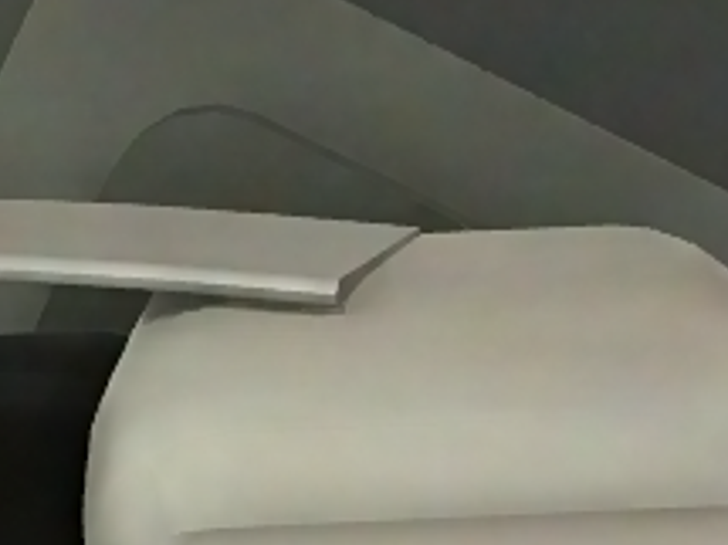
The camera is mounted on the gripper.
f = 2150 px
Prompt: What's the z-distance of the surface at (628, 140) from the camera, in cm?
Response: 23.3

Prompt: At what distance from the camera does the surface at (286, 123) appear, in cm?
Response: 23.1

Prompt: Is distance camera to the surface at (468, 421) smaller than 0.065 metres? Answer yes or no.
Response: no

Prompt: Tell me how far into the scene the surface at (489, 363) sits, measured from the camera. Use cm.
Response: 14.9

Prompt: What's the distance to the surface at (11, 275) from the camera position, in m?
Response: 0.159

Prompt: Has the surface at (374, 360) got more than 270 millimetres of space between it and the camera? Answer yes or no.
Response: no

